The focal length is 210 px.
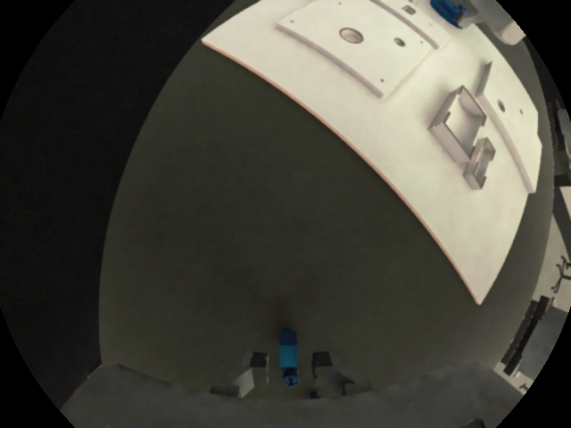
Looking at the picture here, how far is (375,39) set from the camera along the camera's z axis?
120 millimetres

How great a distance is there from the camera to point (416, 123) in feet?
0.431

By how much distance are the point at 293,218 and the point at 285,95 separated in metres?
0.091

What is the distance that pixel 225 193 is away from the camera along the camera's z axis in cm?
13.8

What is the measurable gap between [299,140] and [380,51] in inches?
4.31

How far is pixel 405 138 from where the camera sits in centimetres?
13.2

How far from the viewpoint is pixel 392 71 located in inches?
4.77

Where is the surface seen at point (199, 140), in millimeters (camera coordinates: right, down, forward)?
(-64, -54, 137)

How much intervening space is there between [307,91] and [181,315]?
199 millimetres

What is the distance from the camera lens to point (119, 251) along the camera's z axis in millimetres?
139

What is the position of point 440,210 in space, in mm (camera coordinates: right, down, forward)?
(124, -2, 133)

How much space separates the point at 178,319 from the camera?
0.140m

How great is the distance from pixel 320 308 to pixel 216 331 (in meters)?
0.085

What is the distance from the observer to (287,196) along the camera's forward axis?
139 mm
